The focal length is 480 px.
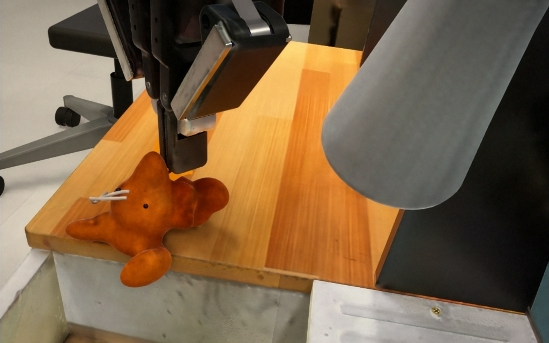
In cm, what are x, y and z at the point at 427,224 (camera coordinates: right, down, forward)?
(7.4, 2.6, 23.1)

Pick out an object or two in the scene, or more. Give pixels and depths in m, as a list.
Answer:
- gray faucet [430, 62]: 0.089 m
- orange stuffed toy [173, 199]: 0.250 m

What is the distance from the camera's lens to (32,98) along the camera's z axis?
1.605 meters

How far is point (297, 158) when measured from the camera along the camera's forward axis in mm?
361

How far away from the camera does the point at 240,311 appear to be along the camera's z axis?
0.282m

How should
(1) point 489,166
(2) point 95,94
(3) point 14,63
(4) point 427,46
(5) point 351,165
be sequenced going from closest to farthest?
(4) point 427,46 < (5) point 351,165 < (1) point 489,166 < (2) point 95,94 < (3) point 14,63

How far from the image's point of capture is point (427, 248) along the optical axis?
9.42 inches

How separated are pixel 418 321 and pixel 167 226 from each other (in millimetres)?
138

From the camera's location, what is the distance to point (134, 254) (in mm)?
246

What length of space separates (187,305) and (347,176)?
0.202 metres

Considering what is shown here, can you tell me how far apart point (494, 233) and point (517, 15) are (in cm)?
17.2

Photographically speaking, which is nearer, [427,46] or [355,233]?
[427,46]

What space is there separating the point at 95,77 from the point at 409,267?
1.768 metres

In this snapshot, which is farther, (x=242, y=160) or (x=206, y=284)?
(x=242, y=160)

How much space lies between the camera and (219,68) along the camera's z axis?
18.1 cm

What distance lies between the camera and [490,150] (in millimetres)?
206

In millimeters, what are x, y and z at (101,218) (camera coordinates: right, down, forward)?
(-92, 25, 252)

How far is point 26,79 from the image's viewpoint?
1.725 meters
